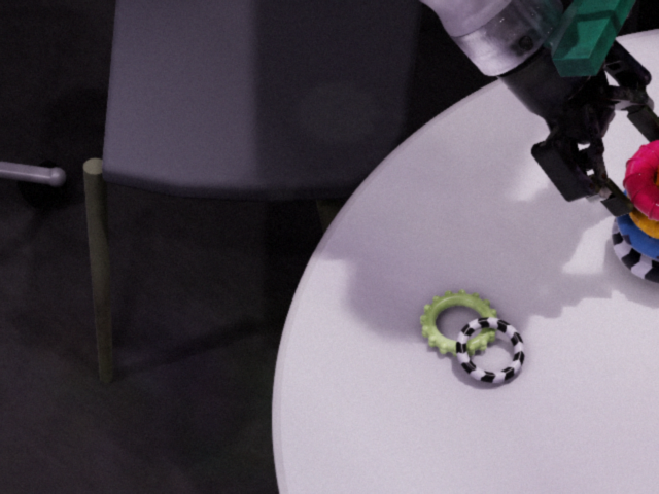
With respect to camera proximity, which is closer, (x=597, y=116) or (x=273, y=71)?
(x=597, y=116)

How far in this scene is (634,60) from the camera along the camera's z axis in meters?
2.116

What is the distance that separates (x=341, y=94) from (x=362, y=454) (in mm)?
1169

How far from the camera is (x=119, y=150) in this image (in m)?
3.090

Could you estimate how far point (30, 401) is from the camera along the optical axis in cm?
339.9

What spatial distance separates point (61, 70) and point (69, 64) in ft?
0.058

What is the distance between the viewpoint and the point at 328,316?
212.8 cm

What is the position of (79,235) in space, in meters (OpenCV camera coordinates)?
(-0.367, -0.017, 3.588)

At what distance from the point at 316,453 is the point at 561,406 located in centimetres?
21.2

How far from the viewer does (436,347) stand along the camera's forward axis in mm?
2104

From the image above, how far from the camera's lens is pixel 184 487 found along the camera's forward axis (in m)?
3.304

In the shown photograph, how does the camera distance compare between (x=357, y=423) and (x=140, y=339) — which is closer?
(x=357, y=423)

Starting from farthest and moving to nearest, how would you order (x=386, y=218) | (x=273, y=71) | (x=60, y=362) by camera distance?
(x=60, y=362) > (x=273, y=71) > (x=386, y=218)

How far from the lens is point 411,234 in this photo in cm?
218.5

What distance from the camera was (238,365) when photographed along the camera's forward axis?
11.261 ft

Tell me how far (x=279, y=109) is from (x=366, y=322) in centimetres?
104.0

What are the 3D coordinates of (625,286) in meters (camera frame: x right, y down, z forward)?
(0.260, 0.035, 2.142)
